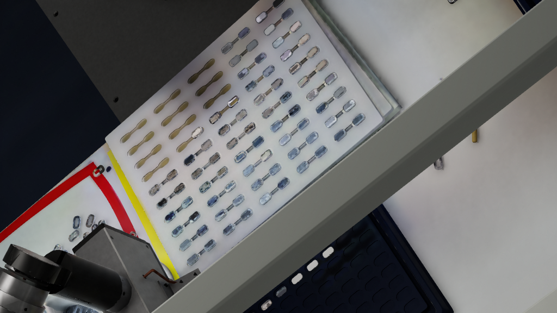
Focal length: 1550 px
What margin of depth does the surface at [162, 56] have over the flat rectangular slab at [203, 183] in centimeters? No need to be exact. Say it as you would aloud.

sixty centimetres

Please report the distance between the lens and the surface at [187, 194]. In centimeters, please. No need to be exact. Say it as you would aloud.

one hundred seventy-one centimetres

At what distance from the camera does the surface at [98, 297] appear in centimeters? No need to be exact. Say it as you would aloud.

one hundred forty-six centimetres

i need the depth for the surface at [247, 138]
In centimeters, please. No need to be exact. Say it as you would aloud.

one hundred sixty-nine centimetres

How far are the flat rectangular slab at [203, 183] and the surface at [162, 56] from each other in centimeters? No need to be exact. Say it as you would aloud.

sixty-four centimetres

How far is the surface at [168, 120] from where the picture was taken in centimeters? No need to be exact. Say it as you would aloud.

one hundred seventy-five centimetres

